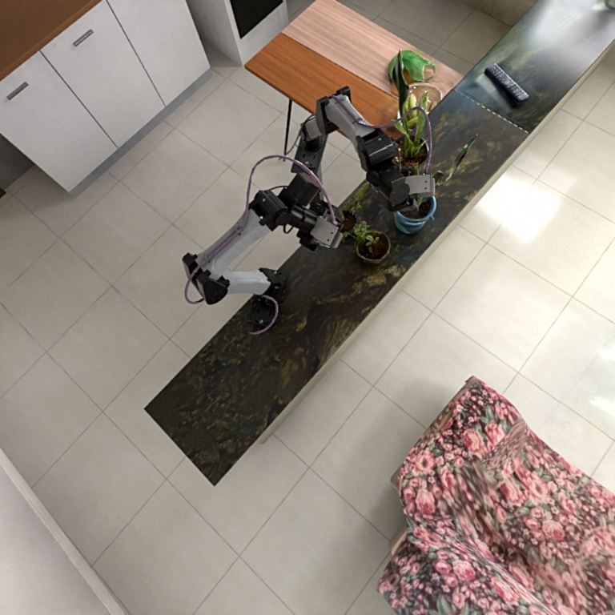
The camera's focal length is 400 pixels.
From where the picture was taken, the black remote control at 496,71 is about 155 cm away.
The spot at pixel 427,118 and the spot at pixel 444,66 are 126 cm apart.
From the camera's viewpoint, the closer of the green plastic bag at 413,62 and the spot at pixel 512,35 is the spot at pixel 512,35.
